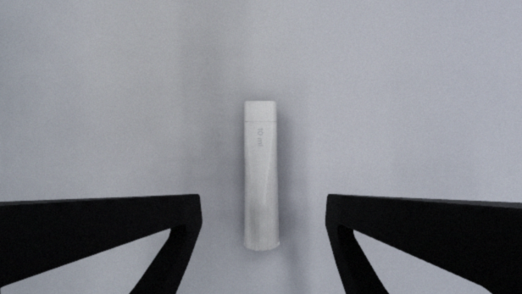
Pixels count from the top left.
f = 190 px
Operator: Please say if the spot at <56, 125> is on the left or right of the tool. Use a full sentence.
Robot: To grasp the spot at <56, 125>, the jaws have to slide left.
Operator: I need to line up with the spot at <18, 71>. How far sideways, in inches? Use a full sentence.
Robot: Laterally, the spot at <18, 71> lies away from the gripper tips by 6.7 in to the left.
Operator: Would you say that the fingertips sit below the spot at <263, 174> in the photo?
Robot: Yes.
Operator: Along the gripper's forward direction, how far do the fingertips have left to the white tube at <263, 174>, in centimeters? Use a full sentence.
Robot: In the gripper's forward direction, the gap from the tips to the white tube at <263, 174> measures 3.1 cm.
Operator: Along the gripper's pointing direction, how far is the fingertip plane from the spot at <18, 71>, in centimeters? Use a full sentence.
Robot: The gripper's remaining advance to be level with the spot at <18, 71> is 6.9 cm.
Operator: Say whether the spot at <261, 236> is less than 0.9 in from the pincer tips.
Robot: No.
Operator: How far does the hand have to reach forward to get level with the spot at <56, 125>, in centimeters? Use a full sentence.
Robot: In the pointing direction, the distance still to close between the jaws and the spot at <56, 125> is 6.0 cm.
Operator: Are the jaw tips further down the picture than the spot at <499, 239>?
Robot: No.
